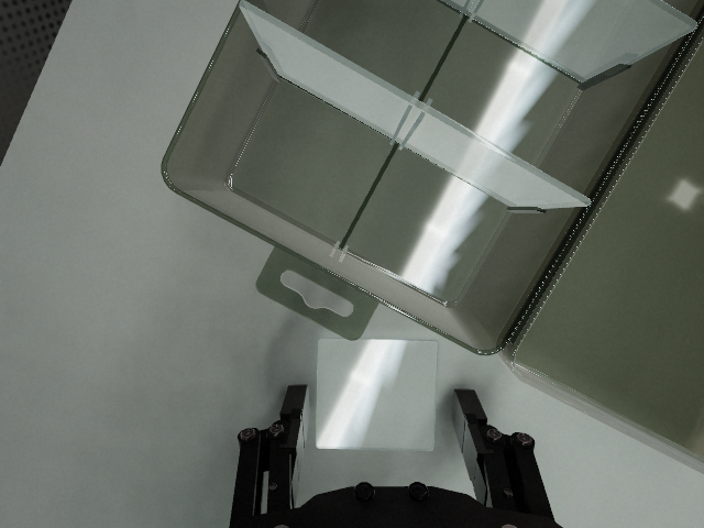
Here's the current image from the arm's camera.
(1) The short clear divider at <393, 406> vs the point at <528, 447>: is the first one nearer the camera? Reply YES or NO.
Solution: NO
(2) Tell me the distance from the camera to the long clear divider at <366, 108>.
Solution: Approximately 5.5 in.
(3) What's the range from the camera to the point at <391, 521>?
Solution: That's 4.4 in.
(4) Find the distance between the point at <239, 520> and the camera.
Solution: Approximately 4.4 in.
(5) How far back from the lens is the point at <365, 486>?
Solution: The point at <365, 486> sits about 4.8 in away.
